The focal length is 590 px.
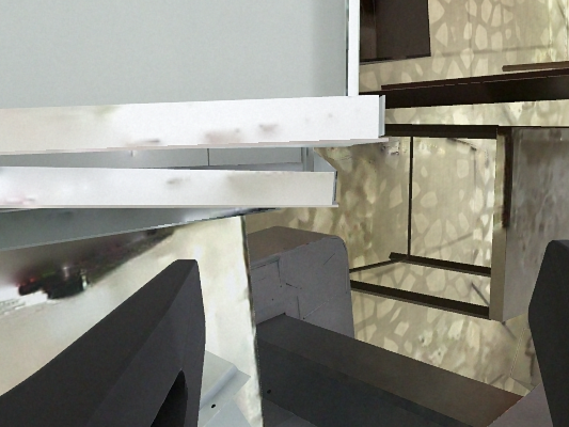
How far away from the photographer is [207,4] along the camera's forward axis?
0.864 ft

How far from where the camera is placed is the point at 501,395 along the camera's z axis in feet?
2.599

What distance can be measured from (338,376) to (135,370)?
89.2 cm

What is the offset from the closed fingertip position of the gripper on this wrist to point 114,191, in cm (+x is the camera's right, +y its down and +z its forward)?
(-7.0, -1.8, 12.0)

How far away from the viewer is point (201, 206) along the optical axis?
8.31 inches

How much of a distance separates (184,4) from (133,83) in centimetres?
4.3

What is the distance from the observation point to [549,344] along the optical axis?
7.6cm

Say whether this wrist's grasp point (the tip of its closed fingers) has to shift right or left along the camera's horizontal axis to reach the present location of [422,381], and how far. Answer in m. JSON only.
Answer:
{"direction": "right", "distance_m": 0.190}

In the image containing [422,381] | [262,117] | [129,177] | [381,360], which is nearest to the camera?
[262,117]

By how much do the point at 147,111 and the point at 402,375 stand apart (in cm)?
78.8

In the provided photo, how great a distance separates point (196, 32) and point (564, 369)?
0.232 meters

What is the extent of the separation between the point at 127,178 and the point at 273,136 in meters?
0.062

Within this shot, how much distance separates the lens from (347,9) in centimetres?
21.2

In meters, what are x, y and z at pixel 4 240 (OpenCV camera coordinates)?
(-0.098, 0.010, 0.208)

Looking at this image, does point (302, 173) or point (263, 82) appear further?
point (263, 82)

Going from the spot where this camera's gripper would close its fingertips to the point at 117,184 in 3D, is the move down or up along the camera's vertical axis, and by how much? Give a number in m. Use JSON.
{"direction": "up", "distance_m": 0.020}

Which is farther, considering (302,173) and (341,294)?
(341,294)

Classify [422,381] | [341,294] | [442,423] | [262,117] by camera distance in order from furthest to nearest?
[341,294] → [422,381] → [442,423] → [262,117]

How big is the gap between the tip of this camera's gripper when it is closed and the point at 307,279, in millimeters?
1131

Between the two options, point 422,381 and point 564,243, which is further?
point 422,381

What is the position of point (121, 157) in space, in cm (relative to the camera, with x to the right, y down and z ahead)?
(-8.5, -2.9, 30.7)

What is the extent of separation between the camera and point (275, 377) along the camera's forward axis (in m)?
1.032

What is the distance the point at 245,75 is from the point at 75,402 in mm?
238

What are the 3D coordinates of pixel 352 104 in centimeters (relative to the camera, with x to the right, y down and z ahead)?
(1.9, -3.1, 16.6)

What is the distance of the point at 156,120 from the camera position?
0.170 meters

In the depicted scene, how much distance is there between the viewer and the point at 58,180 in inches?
7.73

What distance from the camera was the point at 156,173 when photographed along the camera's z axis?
205 millimetres
